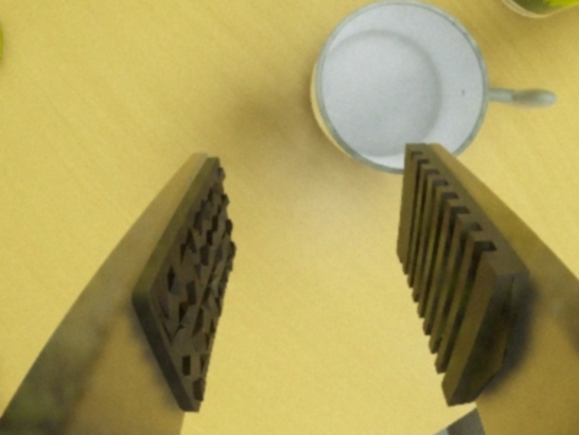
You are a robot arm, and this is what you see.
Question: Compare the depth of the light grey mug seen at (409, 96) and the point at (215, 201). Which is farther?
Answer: light grey mug seen at (409, 96)

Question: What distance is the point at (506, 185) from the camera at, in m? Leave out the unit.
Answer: 0.249

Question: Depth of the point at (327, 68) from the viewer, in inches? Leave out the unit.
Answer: 9.1

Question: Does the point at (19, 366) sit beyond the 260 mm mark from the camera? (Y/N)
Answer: Y

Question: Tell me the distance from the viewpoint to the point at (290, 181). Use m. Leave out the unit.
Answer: 0.264

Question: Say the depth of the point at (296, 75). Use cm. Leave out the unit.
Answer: 24.3

